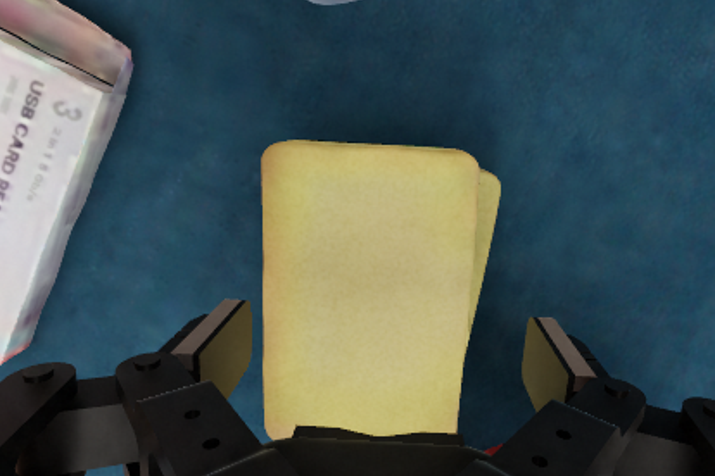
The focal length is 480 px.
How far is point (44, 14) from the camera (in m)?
0.193
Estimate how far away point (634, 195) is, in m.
0.217
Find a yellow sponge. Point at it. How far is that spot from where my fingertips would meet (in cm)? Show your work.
Where the fingertips would meet: pixel (389, 329), depth ≈ 15.5 cm
Yellow sponge: pixel (379, 331), depth ≈ 16.9 cm
Forward = object depth - fingertip depth = 16.9 - 15.5 = 1.4 cm
Right of the fingertips ≈ -0.4 cm
Down from the fingertips ≈ 0.4 cm
Total distance = √(forward² + right² + down²) = √(1.4² + (-0.4)² + 0.4²) = 1.5 cm
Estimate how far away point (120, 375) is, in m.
0.098
